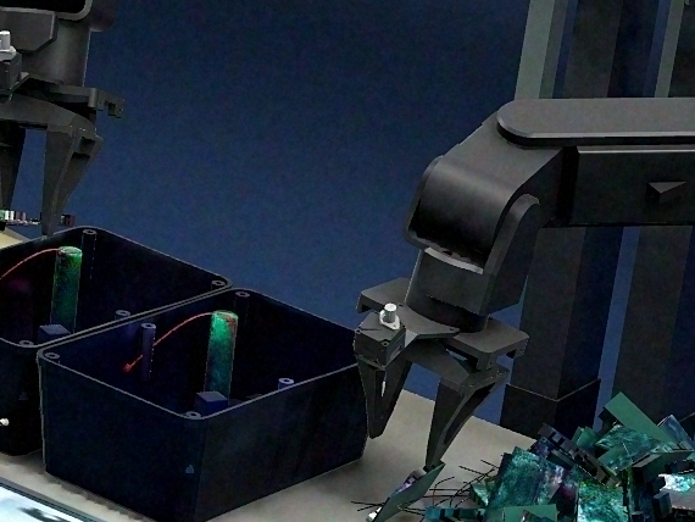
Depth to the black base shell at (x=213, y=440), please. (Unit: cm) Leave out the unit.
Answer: 262
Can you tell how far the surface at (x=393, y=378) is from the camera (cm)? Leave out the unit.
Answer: 270
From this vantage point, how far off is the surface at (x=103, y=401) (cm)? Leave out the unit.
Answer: 263
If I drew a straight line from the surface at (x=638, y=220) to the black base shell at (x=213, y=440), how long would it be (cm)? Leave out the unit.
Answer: 32
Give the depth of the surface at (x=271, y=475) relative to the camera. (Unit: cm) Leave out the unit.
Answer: 269
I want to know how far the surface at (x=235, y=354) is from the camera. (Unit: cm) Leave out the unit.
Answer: 284
